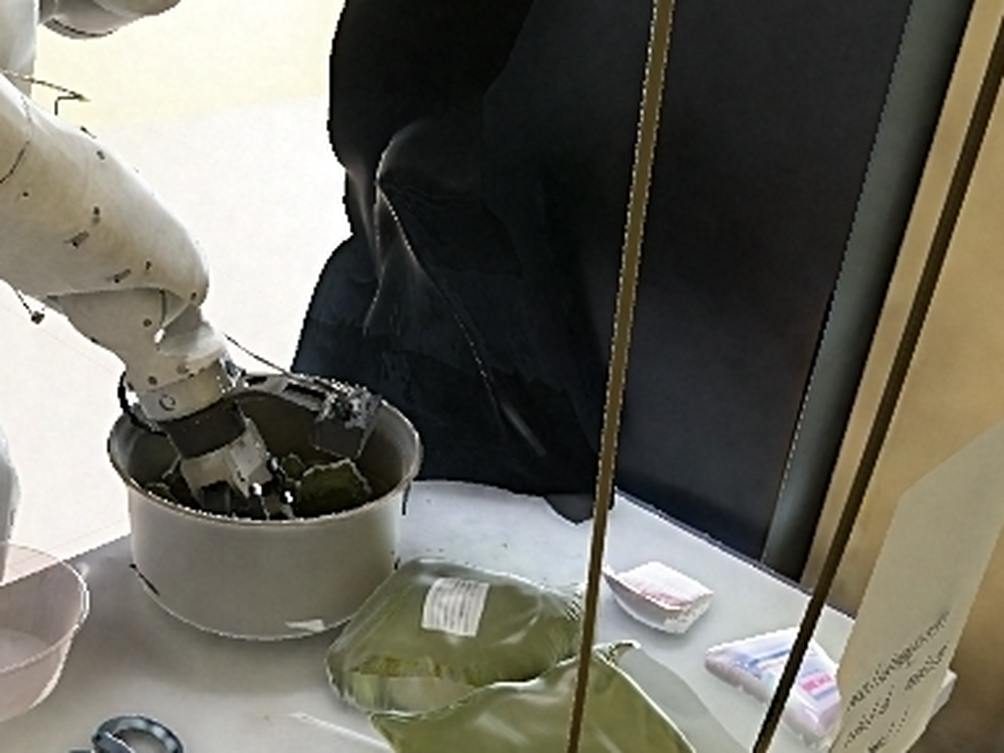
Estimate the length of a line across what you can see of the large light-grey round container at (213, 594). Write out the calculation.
Physical size ≈ 20.2 cm
Opposite edges: (131, 529), (399, 515)
Size in the image = sqrt((399 - 131)^2 + (529 - 515)^2) = 268 px
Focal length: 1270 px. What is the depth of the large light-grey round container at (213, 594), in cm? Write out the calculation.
Distance from the camera = focal length * physical size / size in the image = 1270 * 20.2 / 268 = 95.7 cm
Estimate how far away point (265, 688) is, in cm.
95.6
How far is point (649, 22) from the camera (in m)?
1.08
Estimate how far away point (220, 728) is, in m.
0.92
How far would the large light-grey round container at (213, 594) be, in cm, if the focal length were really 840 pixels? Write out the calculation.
Distance from the camera = focal length * physical size / size in the image = 840 * 20.2 / 268 = 63.3 cm
